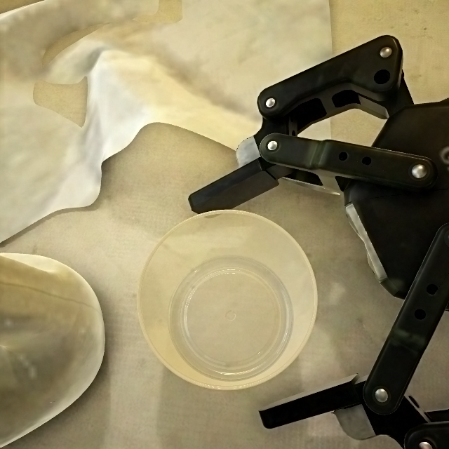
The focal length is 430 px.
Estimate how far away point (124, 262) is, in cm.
22.4
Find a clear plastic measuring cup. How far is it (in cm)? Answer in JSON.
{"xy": [230, 319], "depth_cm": 20.9}
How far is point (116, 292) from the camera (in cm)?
21.9
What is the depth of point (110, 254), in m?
0.226
